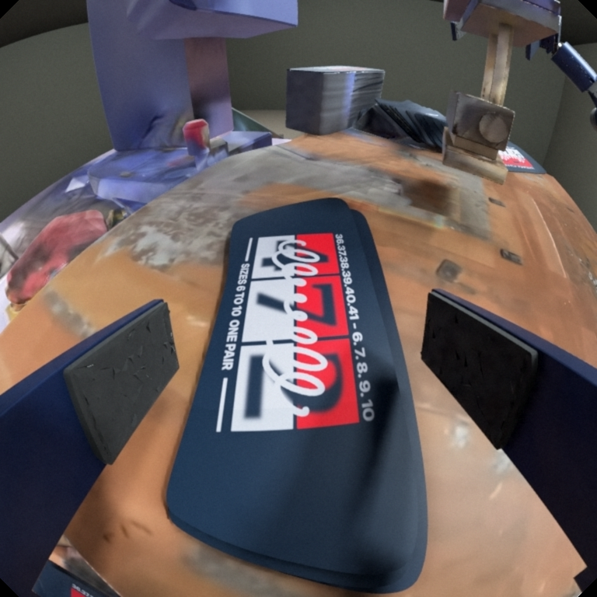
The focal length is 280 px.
[request] Tell me if the surface at x=185, y=42 is farther away than the surface at x=514, y=357.
A: Yes
B: No
[reply] A
[request] What's the 3D distance the surface at x=501, y=96 to the surface at x=131, y=63?
A: 54.2cm
B: 183.3cm
C: 337.2cm
D: 99.7cm
[reply] A
[request] Tell me how far into the scene the surface at x=131, y=63 sits, measured from the camera.
A: 30.7cm
B: 14.6cm
[reply] A
[request] Say how far the surface at x=368, y=74 is from the surface at x=514, y=357.
A: 50.2cm
B: 79.0cm
[reply] A
[request] In terms of distance to the camera, which is greater: the surface at x=278, y=293 or the surface at x=368, y=74?
A: the surface at x=278, y=293
B: the surface at x=368, y=74
[reply] B
[request] What's farther from the viewpoint: the surface at x=314, y=418 or the surface at x=501, y=96?
A: the surface at x=501, y=96
B: the surface at x=314, y=418
[reply] A
